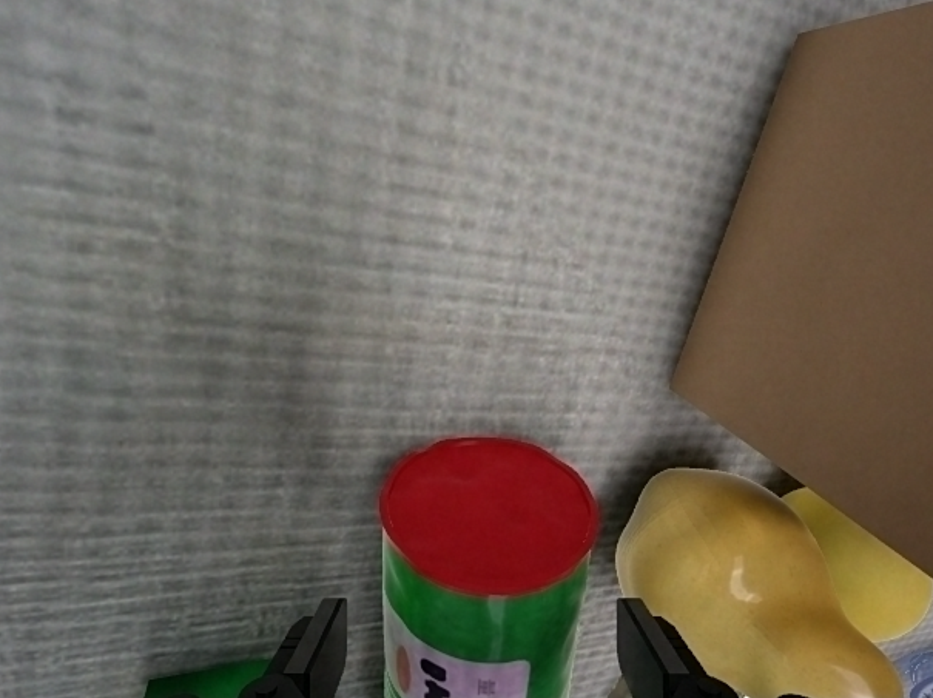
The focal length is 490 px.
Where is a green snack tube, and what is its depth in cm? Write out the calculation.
Pixel: (522, 563)
Edge pixels: (382, 570), (587, 570)
Span in pixels = 587 - 382 = 205 px
Physical span ≈ 5.8 cm
Distance from the camera = focal length · physical span / span in pixels = 490 · 5.8 / 205 = 13.9 cm
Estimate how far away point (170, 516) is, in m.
0.16
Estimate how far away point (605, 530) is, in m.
0.23
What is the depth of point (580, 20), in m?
0.15
